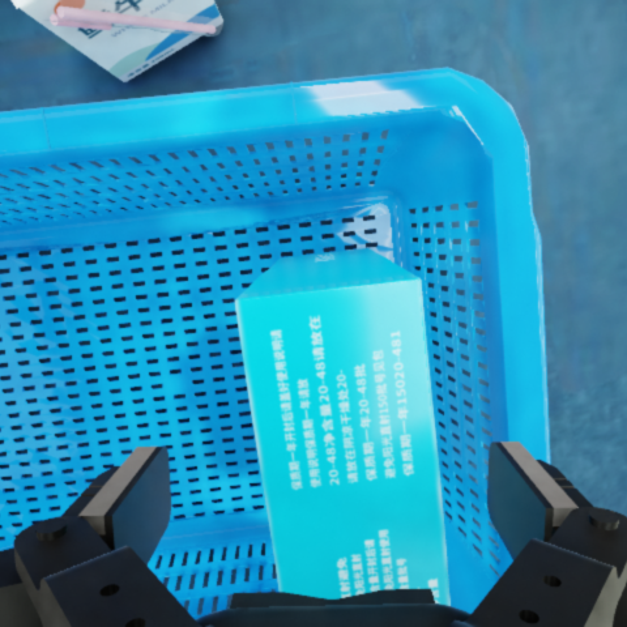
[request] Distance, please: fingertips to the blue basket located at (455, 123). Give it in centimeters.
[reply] 13.3 centimeters, roughly.
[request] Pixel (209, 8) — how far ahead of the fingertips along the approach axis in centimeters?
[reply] About 14.2 centimeters along the axis.
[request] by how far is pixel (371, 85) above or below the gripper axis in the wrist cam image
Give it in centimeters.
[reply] A correction of 11.6 centimeters up.
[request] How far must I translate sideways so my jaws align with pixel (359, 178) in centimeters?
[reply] Probably 1.6 centimeters to the right.
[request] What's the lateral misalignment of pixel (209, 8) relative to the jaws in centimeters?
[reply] Something like 5.7 centimeters to the left.
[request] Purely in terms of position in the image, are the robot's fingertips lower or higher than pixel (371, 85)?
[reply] The robot's fingertips are lower in the image.
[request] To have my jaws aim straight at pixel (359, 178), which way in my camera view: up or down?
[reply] Shift up, then it points at pixel (359, 178).
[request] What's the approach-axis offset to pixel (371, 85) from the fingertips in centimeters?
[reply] Around 6.3 centimeters forward.
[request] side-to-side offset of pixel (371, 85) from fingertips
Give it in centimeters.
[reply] Best guess: 1.6 centimeters to the right.
